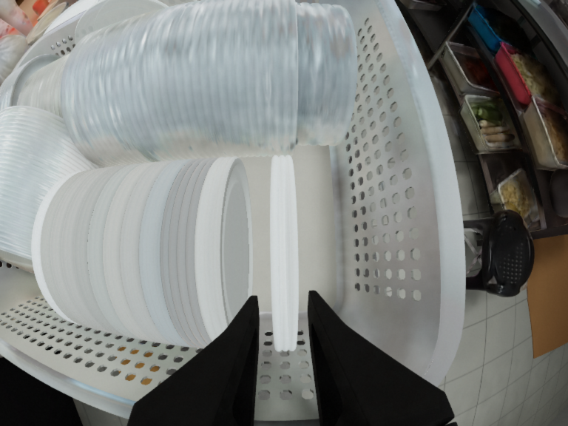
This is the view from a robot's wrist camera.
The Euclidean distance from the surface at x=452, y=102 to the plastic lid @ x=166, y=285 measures 1.76 metres.
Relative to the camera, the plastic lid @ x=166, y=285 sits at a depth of 0.10 metres.
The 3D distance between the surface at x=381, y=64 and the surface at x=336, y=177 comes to 0.11 metres.
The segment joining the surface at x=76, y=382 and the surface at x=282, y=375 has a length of 0.13 metres.
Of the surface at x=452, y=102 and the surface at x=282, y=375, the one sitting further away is the surface at x=452, y=102.
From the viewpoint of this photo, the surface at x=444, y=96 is 1.23 metres away.
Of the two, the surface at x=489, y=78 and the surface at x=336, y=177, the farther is the surface at x=489, y=78.
